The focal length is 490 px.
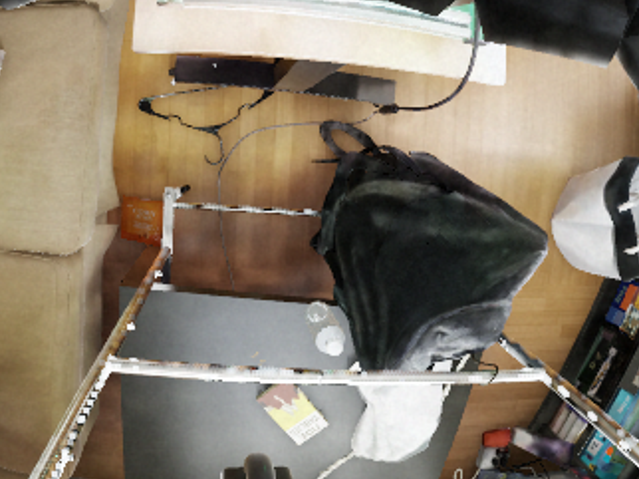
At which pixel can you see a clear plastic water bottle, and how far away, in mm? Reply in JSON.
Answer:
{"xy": [320, 326], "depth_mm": 945}

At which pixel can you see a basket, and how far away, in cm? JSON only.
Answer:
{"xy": [614, 235], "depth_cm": 132.3}

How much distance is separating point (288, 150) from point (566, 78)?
1.059 m

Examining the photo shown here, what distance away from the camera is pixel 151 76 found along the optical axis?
1344mm

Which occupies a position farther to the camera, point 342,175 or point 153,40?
point 342,175

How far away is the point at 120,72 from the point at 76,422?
3.811 ft

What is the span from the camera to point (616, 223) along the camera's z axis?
1.298 meters

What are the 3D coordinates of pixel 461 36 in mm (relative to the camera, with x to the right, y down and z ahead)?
(239, -322, 736)

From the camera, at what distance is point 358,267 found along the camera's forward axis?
1.170m

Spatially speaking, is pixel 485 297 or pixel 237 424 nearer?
pixel 485 297

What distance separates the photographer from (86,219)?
0.987m

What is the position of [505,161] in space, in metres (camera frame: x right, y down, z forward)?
(0.639, -0.261, 1.602)

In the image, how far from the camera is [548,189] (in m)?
1.655

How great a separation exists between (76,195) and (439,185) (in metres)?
0.829

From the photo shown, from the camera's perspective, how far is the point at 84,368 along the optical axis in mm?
1221

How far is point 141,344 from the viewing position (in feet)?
3.395

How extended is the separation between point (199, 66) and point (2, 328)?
0.862 m

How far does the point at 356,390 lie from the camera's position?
115.2 cm

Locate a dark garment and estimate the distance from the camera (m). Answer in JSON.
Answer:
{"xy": [405, 217], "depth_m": 1.058}

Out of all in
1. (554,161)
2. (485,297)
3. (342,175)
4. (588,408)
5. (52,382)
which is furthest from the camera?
(554,161)
